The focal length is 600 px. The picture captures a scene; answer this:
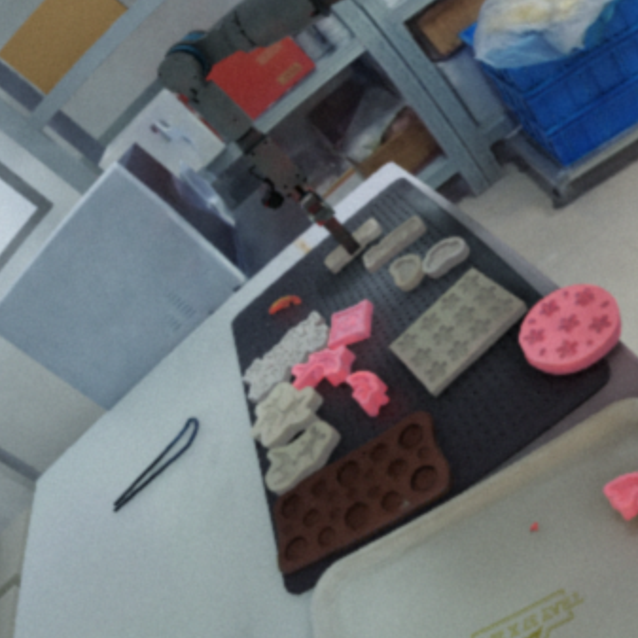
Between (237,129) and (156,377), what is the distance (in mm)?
559

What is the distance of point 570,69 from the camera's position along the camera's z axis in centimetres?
171.0

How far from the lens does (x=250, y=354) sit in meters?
0.94

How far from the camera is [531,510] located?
0.47 meters

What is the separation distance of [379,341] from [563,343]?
262mm

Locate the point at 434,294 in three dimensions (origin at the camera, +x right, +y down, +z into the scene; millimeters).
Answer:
(144, -33, 742)

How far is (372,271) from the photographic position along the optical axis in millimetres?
863

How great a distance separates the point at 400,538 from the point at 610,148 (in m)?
1.81

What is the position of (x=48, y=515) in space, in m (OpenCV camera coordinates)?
(-0.559, 0.395, 1.094)

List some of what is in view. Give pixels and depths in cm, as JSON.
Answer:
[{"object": "brown round button mould", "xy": [379, 483], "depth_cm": 58.8}, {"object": "grey flower sheet mould", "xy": [466, 320], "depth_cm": 65.6}, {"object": "white tray", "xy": [453, 580], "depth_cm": 46.8}]

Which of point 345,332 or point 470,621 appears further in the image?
point 345,332

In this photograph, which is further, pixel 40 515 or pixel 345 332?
pixel 40 515

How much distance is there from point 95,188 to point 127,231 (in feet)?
0.33

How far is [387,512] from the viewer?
0.56m

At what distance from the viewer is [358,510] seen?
0.59m

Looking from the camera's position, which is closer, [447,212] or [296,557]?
[296,557]

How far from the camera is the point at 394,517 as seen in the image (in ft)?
1.80

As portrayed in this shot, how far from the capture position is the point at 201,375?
1.02 metres
